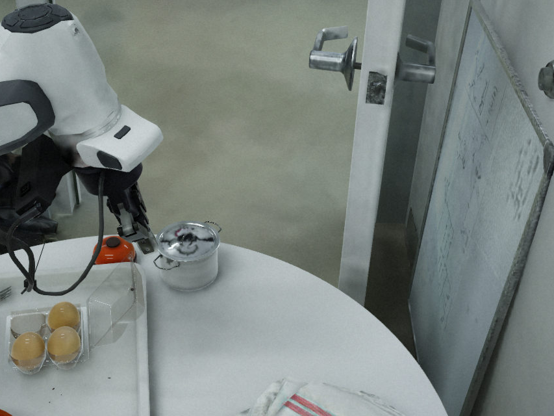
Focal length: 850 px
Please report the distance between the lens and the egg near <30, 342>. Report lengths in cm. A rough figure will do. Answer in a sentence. It's 113 centimetres away.
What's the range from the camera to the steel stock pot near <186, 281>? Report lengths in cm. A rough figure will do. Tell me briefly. Roughly 130 centimetres.
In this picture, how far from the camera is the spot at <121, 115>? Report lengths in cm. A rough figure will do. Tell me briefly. Around 97 centimetres.
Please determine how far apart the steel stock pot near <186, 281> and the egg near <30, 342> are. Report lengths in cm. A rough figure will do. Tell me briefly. About 26 centimetres.
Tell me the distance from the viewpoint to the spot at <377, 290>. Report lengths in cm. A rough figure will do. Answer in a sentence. It's 239 centimetres away.
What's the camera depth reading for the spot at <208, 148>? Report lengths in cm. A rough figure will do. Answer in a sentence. Its depth is about 292 centimetres.
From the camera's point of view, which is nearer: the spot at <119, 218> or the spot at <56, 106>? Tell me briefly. Going with the spot at <56, 106>.
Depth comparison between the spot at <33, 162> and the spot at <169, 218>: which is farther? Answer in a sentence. The farther one is the spot at <169, 218>.
